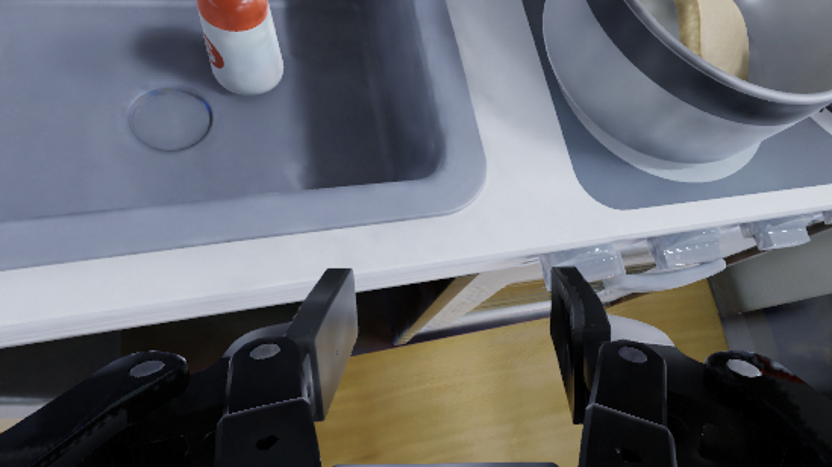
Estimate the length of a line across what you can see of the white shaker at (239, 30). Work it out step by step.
Actual size ≈ 3.1 cm
Endpoints: (204, 39), (272, 23)
Size in the image = √((272 - 204)² + (39 - 23)²) = 70 px
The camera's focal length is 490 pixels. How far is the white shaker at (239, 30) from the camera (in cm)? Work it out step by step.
Depth = focal length × actual size / size in the image = 490 × 3.1 / 70 = 21.7 cm
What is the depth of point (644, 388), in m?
0.079
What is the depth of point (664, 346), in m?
0.097
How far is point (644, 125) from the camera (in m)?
0.192
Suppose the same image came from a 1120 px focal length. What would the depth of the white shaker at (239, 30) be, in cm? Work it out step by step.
Depth = focal length × actual size / size in the image = 1120 × 3.1 / 70 = 49.6 cm
